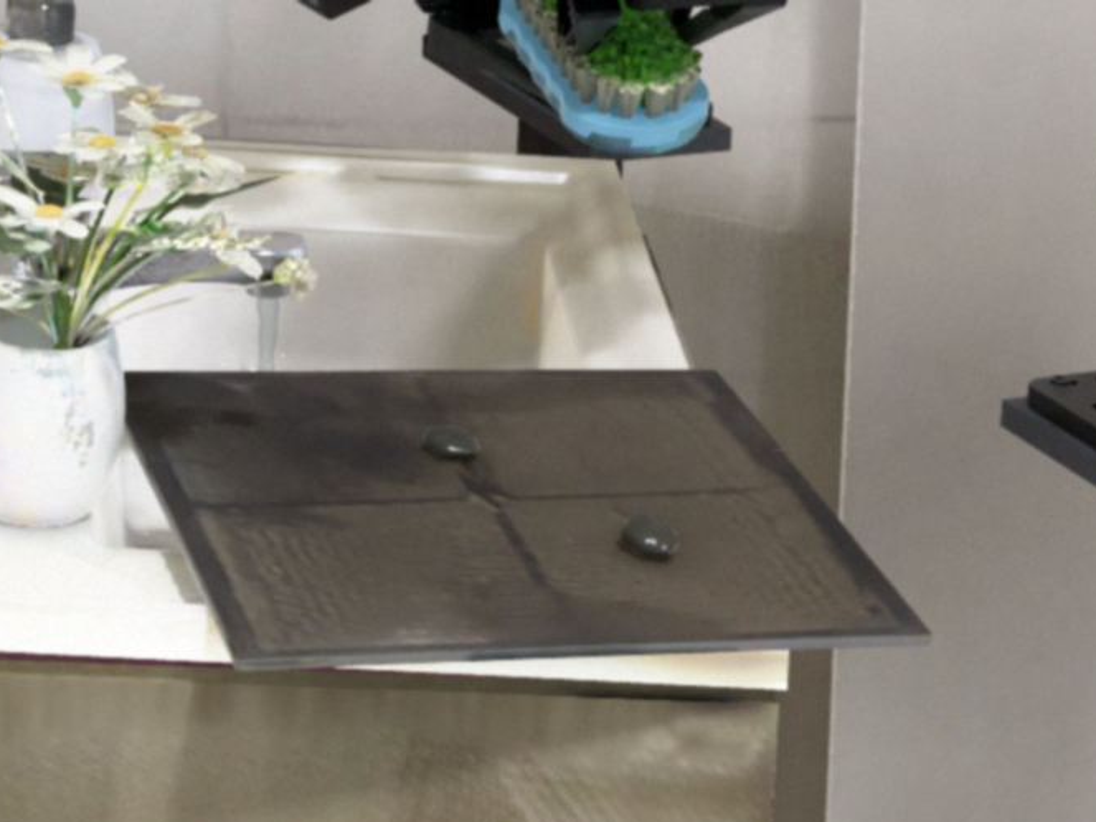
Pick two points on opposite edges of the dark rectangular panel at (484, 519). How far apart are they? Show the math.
Actual span: about 27.4 cm
Edge pixels: (168, 521), (838, 517)
Span in pixels = sqrt((838 - 168)^2 + (521 - 517)^2) = 670 px
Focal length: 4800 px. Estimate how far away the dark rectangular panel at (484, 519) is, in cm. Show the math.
Depth = focal length * actual span / span in pixels = 4800 * 27.4 / 670 = 196.3 cm
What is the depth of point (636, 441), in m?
2.012
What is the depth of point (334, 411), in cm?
201.1
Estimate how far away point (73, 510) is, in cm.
190.9
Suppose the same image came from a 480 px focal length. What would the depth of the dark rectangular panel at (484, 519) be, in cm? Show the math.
Depth = focal length * actual span / span in pixels = 480 * 27.4 / 670 = 19.6 cm
